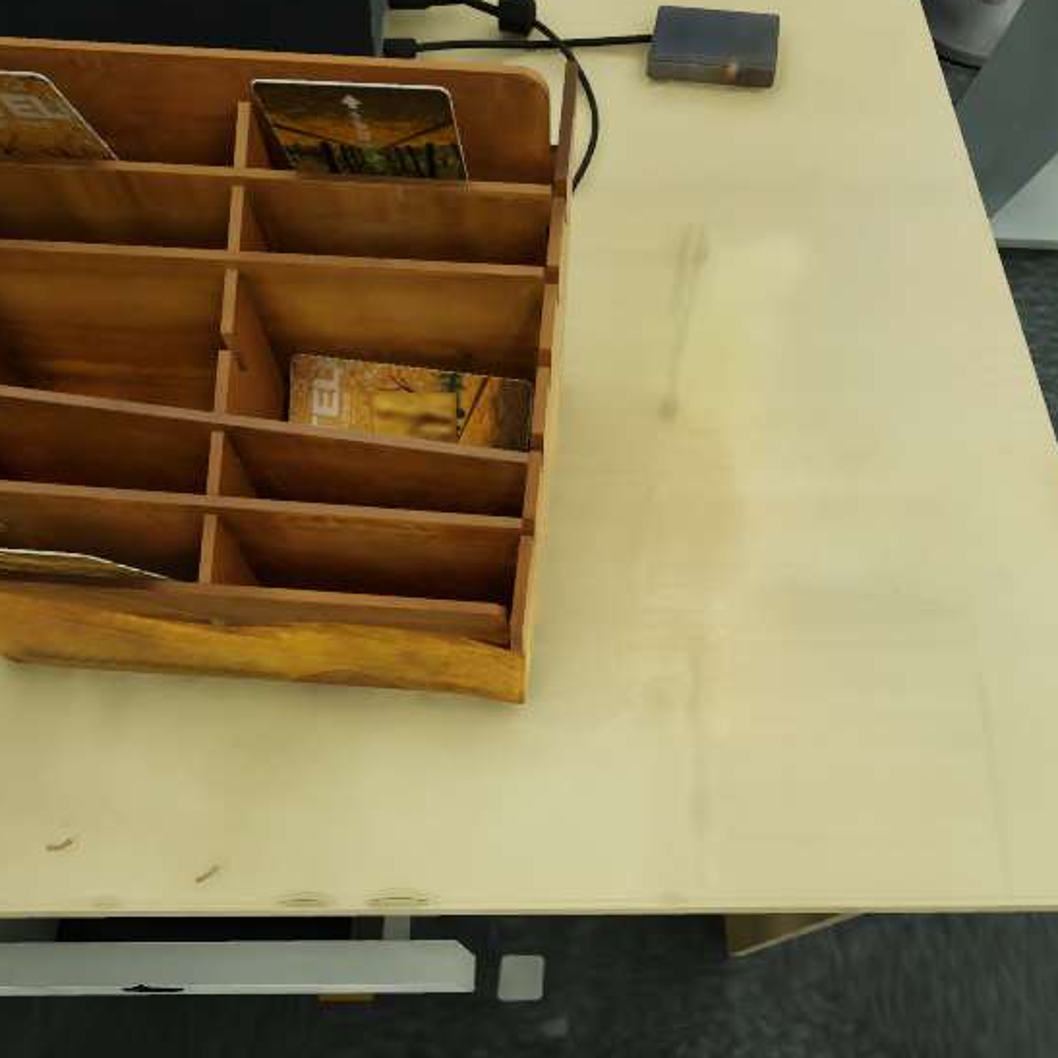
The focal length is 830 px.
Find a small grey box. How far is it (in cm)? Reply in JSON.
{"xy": [720, 35], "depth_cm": 45.7}
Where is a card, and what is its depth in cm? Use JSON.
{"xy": [302, 111], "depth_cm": 23.2}
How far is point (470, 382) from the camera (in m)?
0.29
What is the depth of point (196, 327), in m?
0.28
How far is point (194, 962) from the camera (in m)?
0.29
